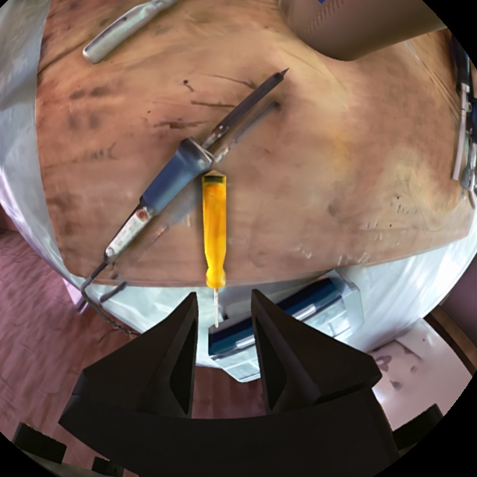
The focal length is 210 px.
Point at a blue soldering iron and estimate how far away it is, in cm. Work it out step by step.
Pixel: (181, 171)
Endpoints: (177, 148), (204, 171)
Size in pixels = sqrt((204 - 177)^2 + (171 - 148)^2) = 35 px
Real size: about 2.5 cm
Distance = focal length * real size / size in pixels = 210 * 2.5 / 35 = 15.0 cm
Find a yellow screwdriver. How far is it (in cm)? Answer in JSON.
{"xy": [217, 234], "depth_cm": 16.2}
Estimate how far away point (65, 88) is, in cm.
13.0
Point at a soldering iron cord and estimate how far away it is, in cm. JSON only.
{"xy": [94, 306], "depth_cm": 22.3}
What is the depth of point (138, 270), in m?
0.195
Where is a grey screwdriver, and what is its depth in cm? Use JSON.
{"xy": [114, 37], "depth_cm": 10.4}
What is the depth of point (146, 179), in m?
0.164
